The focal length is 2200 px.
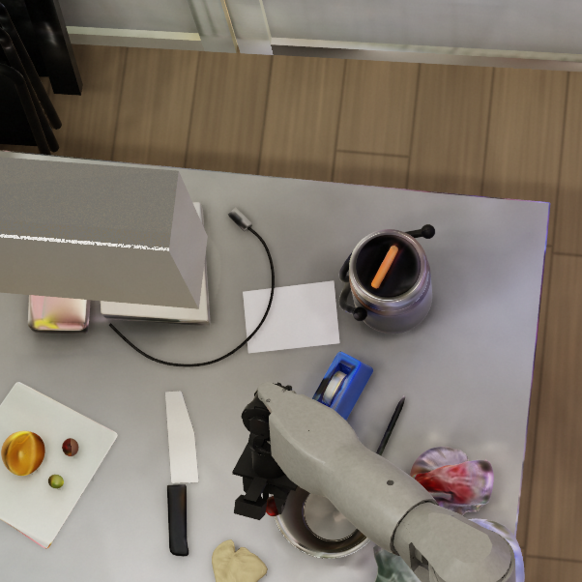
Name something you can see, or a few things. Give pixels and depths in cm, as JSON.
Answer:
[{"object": "black cable", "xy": [237, 218], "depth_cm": 367.6}, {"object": "beige cloth", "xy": [232, 577], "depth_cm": 352.5}, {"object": "metal canister", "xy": [392, 277], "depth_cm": 343.2}, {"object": "blue tape dispenser", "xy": [338, 375], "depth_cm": 352.2}, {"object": "white paper", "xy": [309, 304], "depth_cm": 364.1}, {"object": "black handled cleaver", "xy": [176, 442], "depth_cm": 360.2}]

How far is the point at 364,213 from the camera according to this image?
12.052ft

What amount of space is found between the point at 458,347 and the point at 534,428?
815 millimetres

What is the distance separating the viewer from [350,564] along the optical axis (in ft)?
11.589

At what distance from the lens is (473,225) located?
365.3cm

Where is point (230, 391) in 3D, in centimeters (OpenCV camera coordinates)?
(-9.9, 16.4, 361.8)

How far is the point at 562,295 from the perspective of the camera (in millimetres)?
4432

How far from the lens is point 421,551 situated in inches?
118.33

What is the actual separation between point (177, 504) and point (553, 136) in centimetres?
136.2

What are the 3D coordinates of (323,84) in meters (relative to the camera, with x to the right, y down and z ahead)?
(0.067, -0.429, 4.580)

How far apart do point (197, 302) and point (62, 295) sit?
0.107 metres

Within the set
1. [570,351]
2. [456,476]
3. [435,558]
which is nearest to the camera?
[435,558]

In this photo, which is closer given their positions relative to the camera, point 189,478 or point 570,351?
point 189,478

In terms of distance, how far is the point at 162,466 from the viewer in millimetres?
3596

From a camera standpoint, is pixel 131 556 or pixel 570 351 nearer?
pixel 131 556

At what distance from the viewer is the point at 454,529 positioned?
9.834 feet

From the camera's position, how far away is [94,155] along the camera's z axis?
180.45 inches

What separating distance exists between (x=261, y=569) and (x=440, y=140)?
130.3 cm
